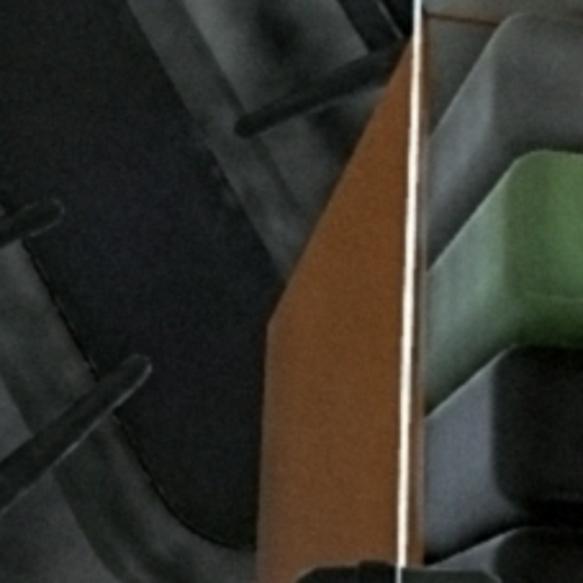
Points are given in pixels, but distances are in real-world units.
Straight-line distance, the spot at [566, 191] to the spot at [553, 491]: 0.023 meters.
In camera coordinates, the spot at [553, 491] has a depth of 0.100 meters.
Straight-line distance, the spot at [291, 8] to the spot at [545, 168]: 0.427 meters.
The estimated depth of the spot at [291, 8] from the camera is 0.518 meters.
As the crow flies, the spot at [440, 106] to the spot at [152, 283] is 0.321 meters.
